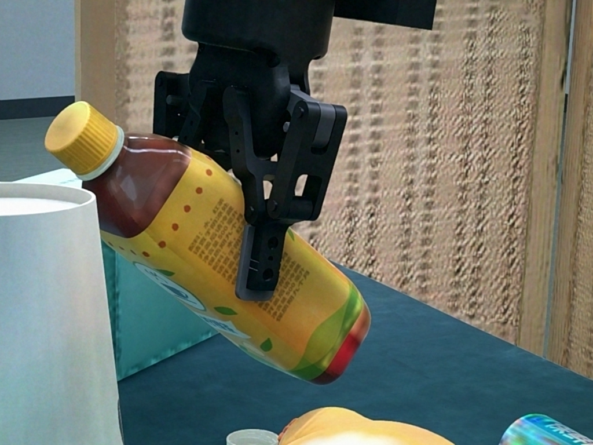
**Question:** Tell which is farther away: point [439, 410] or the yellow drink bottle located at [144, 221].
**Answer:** Point [439, 410].

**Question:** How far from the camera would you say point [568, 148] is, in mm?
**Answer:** Roughly 1565 millimetres.

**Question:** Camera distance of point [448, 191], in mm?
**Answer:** Roughly 1525 millimetres.

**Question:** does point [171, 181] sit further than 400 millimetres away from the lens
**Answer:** Yes.

